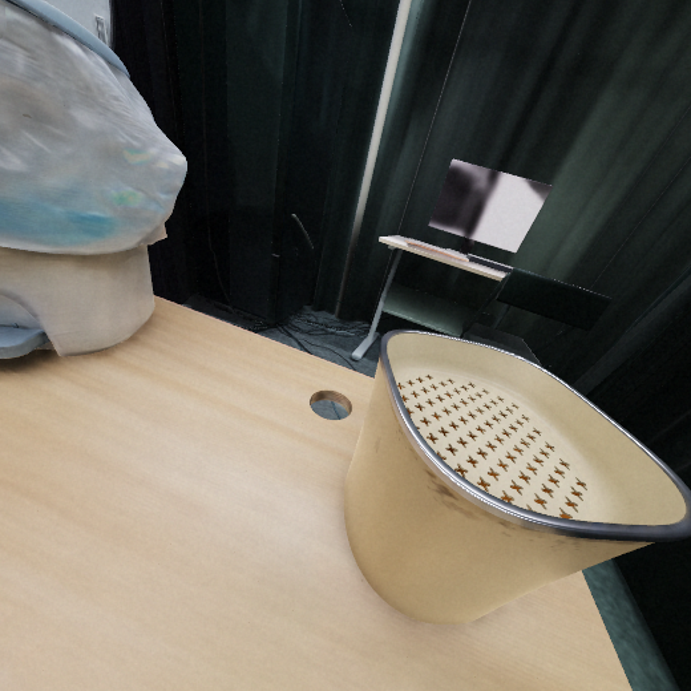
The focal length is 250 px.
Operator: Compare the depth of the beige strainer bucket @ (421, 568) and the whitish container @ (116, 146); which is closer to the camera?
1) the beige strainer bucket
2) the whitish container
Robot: 1
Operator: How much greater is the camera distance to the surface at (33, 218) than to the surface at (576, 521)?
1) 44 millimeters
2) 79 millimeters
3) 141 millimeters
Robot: 3
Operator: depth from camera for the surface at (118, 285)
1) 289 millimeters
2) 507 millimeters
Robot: 1
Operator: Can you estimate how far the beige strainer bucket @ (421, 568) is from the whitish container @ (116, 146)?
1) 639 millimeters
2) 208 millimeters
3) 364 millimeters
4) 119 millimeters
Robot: 3
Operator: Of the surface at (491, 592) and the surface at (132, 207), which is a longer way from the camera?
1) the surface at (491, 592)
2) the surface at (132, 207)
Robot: 2
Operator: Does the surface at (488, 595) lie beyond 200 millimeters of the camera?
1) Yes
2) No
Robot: 2
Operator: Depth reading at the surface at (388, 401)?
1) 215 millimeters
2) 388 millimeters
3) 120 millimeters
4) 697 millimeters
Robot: 3
